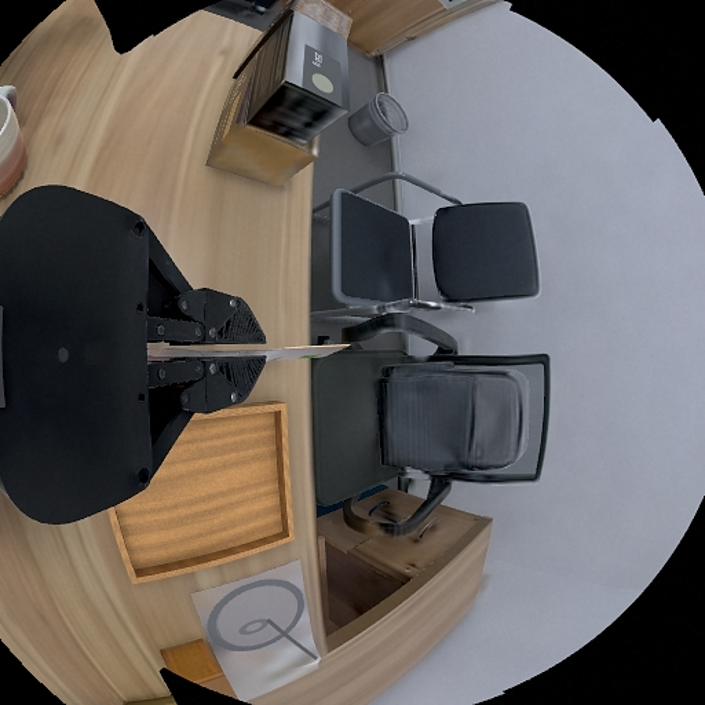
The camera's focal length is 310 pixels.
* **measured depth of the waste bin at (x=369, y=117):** 133.7 centimeters
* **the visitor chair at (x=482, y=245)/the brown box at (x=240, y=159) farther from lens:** The visitor chair
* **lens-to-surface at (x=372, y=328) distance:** 76.1 centimeters
